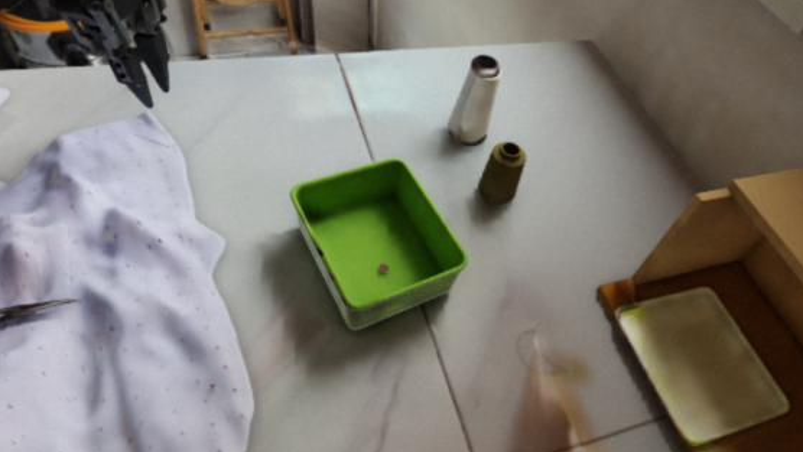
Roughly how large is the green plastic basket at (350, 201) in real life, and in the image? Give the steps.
Real span ≈ 15.3 cm
Edges: (348, 169), (414, 306)
Span in pixels = √((414 - 348)² + (306 - 169)²) = 152 px
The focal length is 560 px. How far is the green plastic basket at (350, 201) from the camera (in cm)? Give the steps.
Distance = focal length × real span / span in pixels = 560 × 15.3 / 152 = 56.4 cm
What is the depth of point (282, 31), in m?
2.044
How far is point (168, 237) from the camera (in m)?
0.515
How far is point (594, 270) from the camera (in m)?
0.614
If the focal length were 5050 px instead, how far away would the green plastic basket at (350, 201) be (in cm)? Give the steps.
Distance = focal length × real span / span in pixels = 5050 × 15.3 / 152 = 508.3 cm
